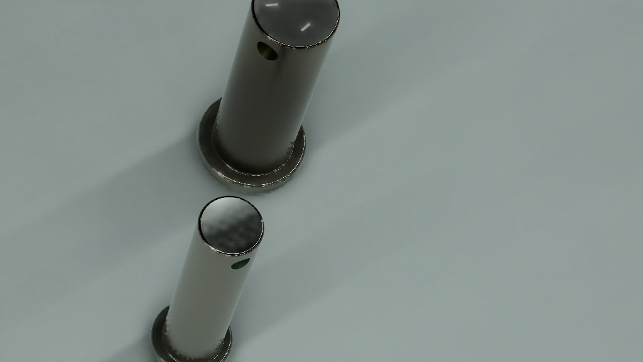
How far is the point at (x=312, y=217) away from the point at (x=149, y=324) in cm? 5.0 cm.
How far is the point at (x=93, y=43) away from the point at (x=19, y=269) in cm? 6.5 cm.
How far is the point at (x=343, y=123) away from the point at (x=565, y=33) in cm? 6.7 cm.
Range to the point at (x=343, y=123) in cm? 56.8 cm.
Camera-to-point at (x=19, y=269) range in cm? 53.4 cm.
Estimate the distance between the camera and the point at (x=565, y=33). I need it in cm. 59.2 cm.
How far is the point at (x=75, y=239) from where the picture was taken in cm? 54.0 cm.
